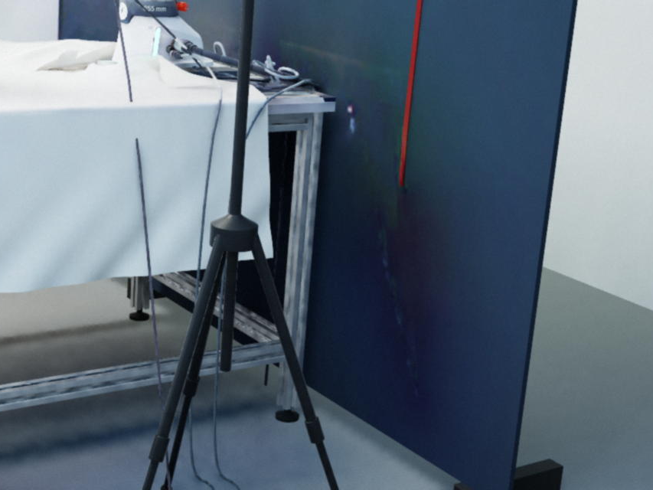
Estimate the distance from the camera to the spot at pixel (292, 439). Use metres. Number only.
=> 2.82
Could you estimate how far the spot at pixel (456, 164) is from the camera in metres? Number only.
=> 2.47
From this vantage point, how far off is the spot at pixel (172, 214) in metres? Number only.
=> 2.54
Depth of the spot at pixel (310, 458) from the viewer in metres? Number only.
=> 2.73
If I drew a straight line from the spot at pixel (368, 94) to the spot at pixel (456, 164), how long would it be in metres? Number only.
=> 0.31
Is the camera more than 2 m away from the spot at pixel (115, 344)? Answer yes or no.
=> Yes.
I'd like to know the distance between the spot at pixel (172, 214) and the spot at pixel (115, 344). Use metres. Number only.
=> 0.84
please estimate depth for the spot at pixel (200, 124)
Use metres. Number only.
=> 2.54
